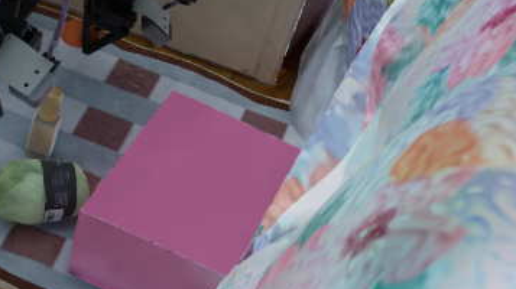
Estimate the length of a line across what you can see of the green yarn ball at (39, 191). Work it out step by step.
Physical size ≈ 8.3 cm
Edge pixels: (39, 158), (39, 223)
Apparent size = 223 - 158 = 65 px
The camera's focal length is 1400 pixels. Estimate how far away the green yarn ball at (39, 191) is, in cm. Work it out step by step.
Depth = focal length * physical size / apparent size = 1400 * 8.3 / 65 = 178.8 cm
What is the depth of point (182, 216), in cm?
174.7
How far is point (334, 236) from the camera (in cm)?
92.5
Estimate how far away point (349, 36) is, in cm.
208.1
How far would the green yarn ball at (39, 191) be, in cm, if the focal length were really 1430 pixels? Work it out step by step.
Depth = focal length * physical size / apparent size = 1430 * 8.3 / 65 = 182.6 cm
